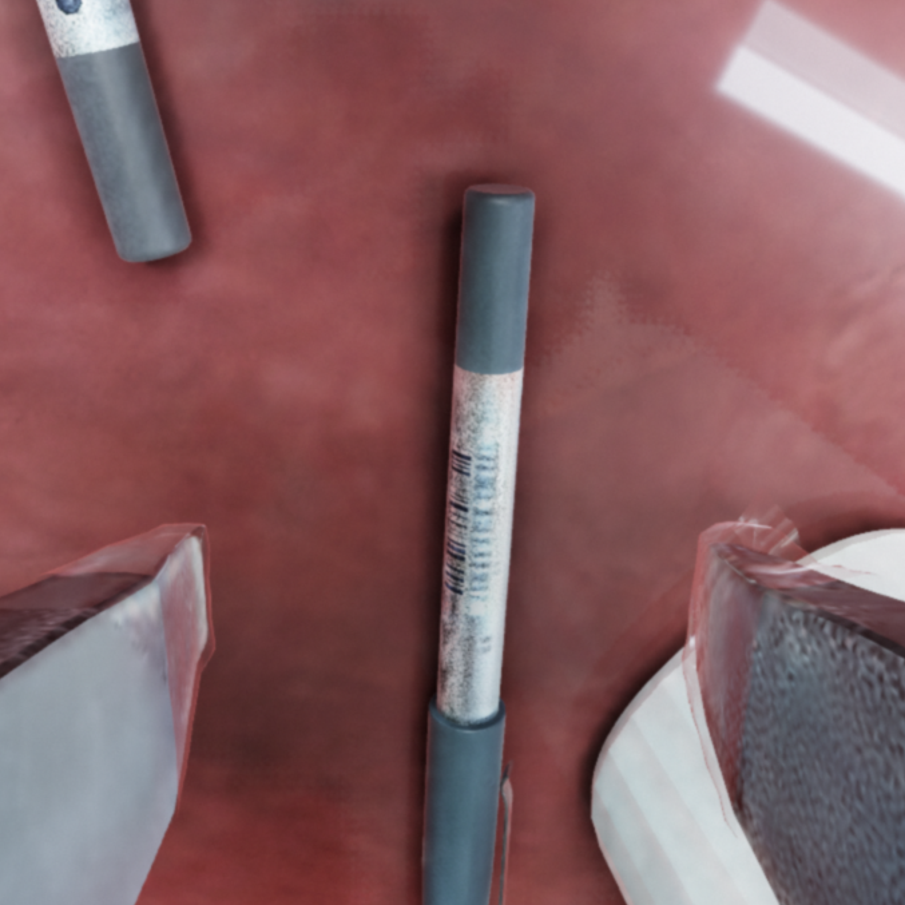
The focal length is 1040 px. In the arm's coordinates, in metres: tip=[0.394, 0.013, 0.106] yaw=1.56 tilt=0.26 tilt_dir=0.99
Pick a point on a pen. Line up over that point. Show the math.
Pen: at (501, 242)
Spot straight below the gripper: (347, 381)
Offset right in the picture ≈ 0.018 m
Offset up in the picture ≈ 0.020 m
Picture right, in the arm's axes = (cos(yaw), sin(yaw)) = (cos(1.56), sin(1.56)) = (0.011, 1.000)
Picture up, in the arm's axes = (-sin(yaw), cos(yaw)) = (-1.000, 0.011)
Move = offset right × picture right + offset up × picture up = 0.018 × (0.011, 1.000) + 0.020 × (-1.000, 0.011) = (-0.020, 0.018) m
Target = tip + move = (0.394, 0.013) + (-0.020, 0.018) = (0.374, 0.031) m
Distance to move = √((-0.020)² + 0.018²) = 0.027 m
Lined up before moving (within 0.02 m)? 0.027 ≥ 0.02, so no
